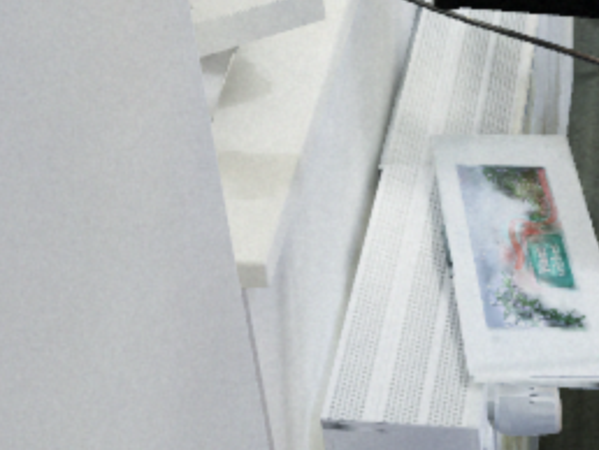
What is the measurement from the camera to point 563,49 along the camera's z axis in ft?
3.268

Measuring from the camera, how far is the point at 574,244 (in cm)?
129.2

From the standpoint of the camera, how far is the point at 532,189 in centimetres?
134.6

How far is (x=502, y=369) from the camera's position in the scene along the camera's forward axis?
1.172 m

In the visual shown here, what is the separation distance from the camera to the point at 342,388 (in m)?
1.186

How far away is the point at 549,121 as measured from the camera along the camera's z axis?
176.2cm

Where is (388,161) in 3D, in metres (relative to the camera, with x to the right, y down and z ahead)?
(0.077, -0.055, 1.404)

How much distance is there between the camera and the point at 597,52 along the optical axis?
8.219 feet

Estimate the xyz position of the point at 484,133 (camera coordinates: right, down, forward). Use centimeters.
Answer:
(16.1, -8.0, 142.2)

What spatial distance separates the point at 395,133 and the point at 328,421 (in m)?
0.356

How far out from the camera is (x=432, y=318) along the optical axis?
123.5 centimetres

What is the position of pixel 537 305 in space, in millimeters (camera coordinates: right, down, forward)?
(180, 61, 1231)

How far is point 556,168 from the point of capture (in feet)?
4.503
